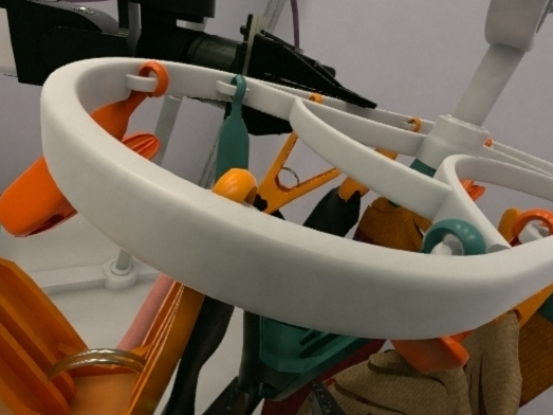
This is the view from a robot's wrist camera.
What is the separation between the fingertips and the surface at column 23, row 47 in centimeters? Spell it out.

Twenty-six centimetres.

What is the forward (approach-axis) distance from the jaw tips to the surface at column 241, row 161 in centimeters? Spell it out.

Seven centimetres.

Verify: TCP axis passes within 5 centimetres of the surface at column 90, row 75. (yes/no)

No.

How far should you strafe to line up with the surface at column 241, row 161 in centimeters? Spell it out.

Two centimetres left.

